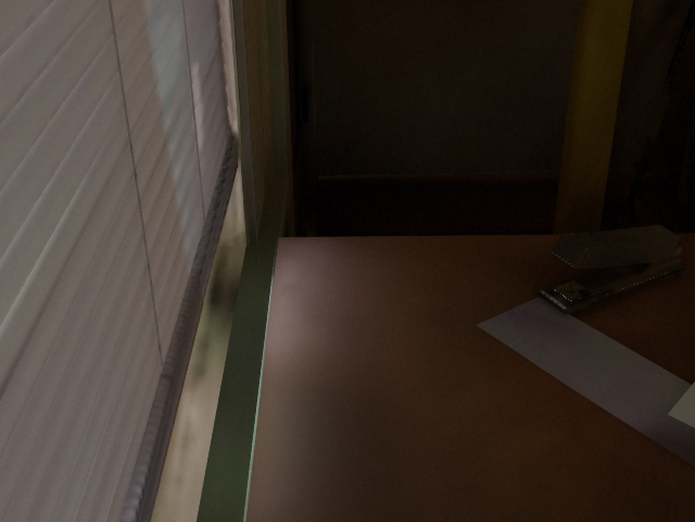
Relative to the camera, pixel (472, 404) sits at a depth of 29.0 inches.
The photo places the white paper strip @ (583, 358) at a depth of 30.8 inches.
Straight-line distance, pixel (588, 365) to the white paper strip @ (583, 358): 0.4 inches.
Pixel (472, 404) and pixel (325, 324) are 6.1 inches apart.
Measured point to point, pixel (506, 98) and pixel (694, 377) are 75.9 inches apart.
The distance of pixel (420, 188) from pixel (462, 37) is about 16.4 inches.
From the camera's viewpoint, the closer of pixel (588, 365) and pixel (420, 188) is pixel (588, 365).
